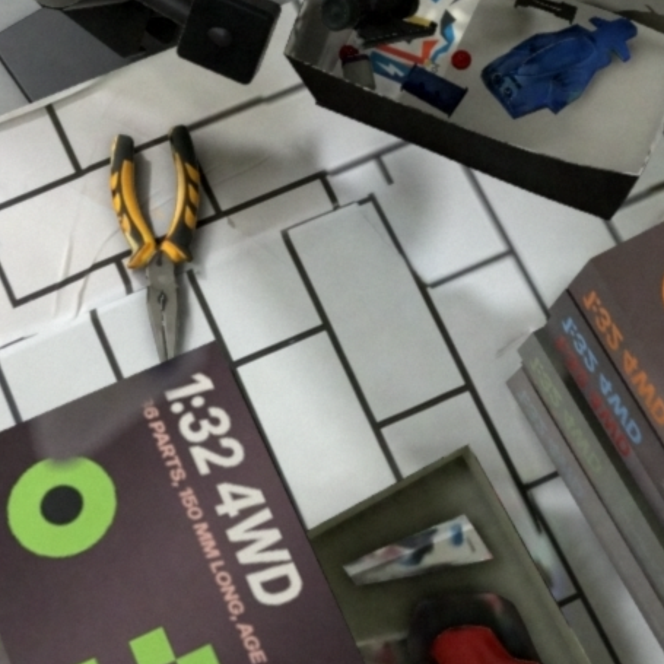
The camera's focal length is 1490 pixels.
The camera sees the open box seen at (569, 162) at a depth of 91.8 centimeters.
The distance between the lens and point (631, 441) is 77.8 centimeters.
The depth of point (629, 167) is 96.1 centimeters.
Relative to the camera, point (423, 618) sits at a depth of 84.4 centimeters.
